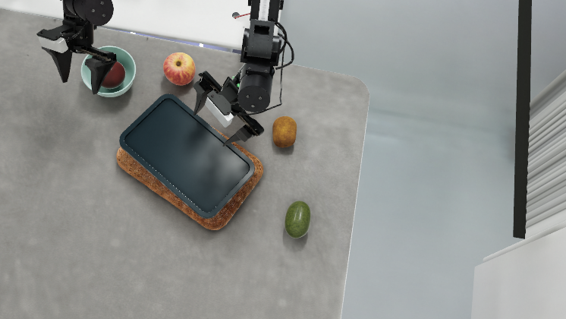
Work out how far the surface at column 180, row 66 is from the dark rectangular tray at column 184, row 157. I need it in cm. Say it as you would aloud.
Twenty-two centimetres.
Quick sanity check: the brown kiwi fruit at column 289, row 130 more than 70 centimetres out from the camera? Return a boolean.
True
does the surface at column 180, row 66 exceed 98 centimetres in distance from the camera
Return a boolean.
True
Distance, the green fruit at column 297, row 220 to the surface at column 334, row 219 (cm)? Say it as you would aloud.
Eleven centimetres.
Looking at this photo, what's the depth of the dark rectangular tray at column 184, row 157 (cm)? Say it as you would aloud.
One hundred thirty-eight centimetres.
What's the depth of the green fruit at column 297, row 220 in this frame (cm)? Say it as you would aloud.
One hundred thirty-six centimetres.
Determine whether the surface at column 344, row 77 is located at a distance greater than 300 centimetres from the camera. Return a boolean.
False
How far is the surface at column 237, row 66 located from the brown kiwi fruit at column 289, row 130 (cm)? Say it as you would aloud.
Twenty-two centimetres.
